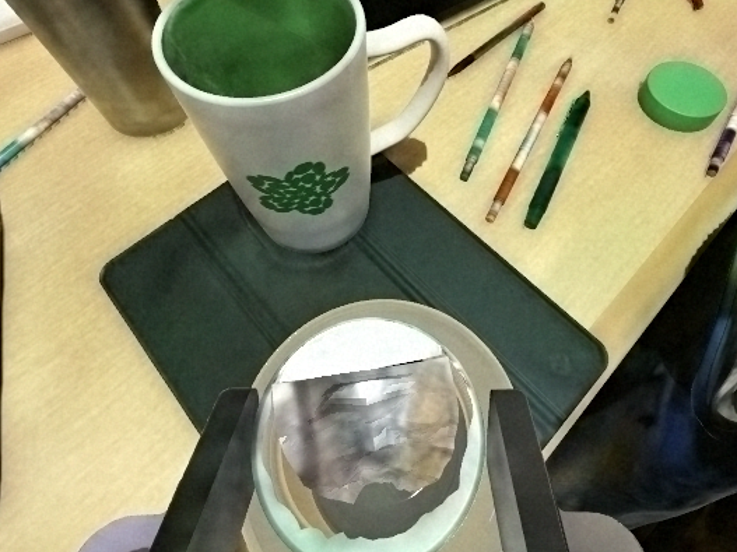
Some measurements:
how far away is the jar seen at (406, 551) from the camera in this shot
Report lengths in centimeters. Approx. 10 cm
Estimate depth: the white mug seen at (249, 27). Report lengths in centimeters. Approx. 22 cm
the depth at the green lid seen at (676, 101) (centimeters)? Approx. 33 cm
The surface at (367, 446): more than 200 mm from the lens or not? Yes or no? No
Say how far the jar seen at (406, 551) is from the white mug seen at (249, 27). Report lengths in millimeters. Approx. 221 mm
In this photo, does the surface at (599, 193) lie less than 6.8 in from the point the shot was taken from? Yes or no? No
